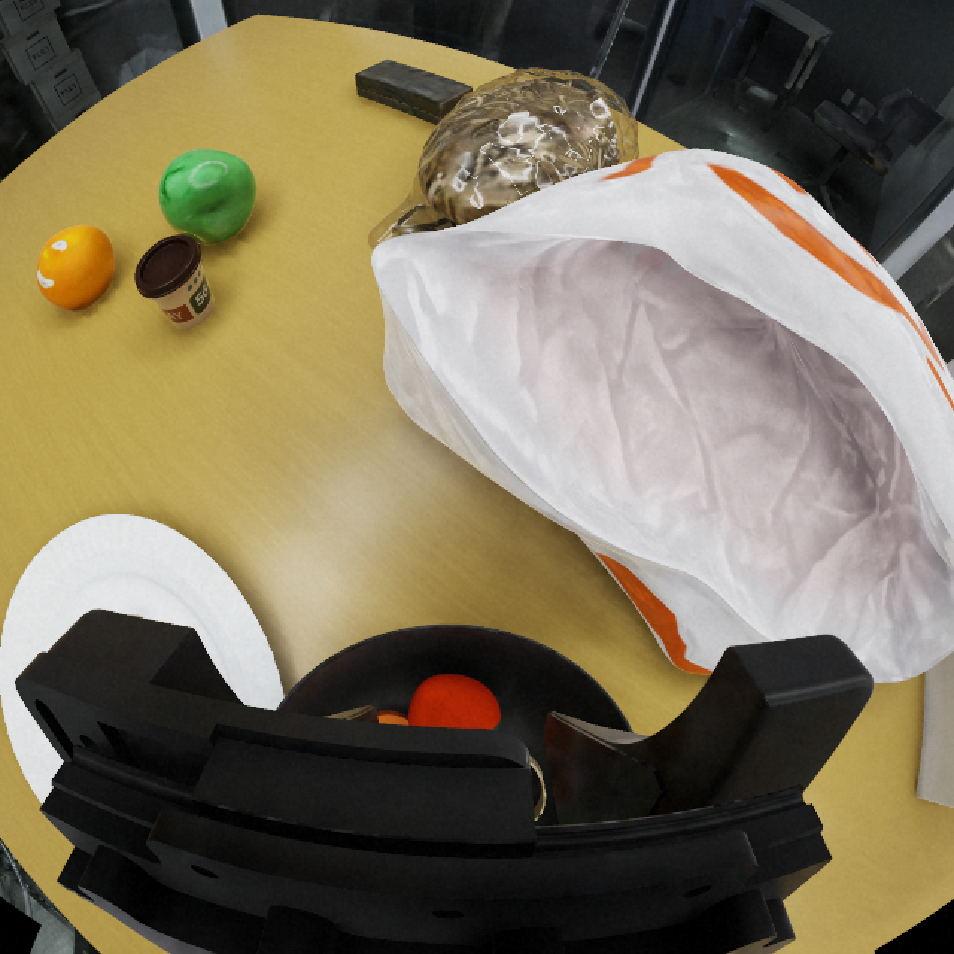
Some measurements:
[request] I need the approach-axis distance from the fingertips to the green fruit at column 196, row 204.
[reply] ~22.1 cm.
[request] How far does the orange fruit at column 78, row 272 sit from the gripper fingertips?
[reply] ~41.3 cm.
[request] Work out how far the gripper fingertips are from the spot at column 339, row 532.
[reply] ~14.8 cm.
[request] How far above or below the gripper's pointing line is the green fruit at column 196, row 204 in the wrist camera image?
[reply] 21.4 cm up.
[request] What is the lateral distance, with direction, from the gripper tips to the green fruit at column 196, row 204?
[reply] 20.1 cm to the left.
[request] Left or right: which way must the jaws travel to line up with the spot at column 580, row 675?
[reply] Right.
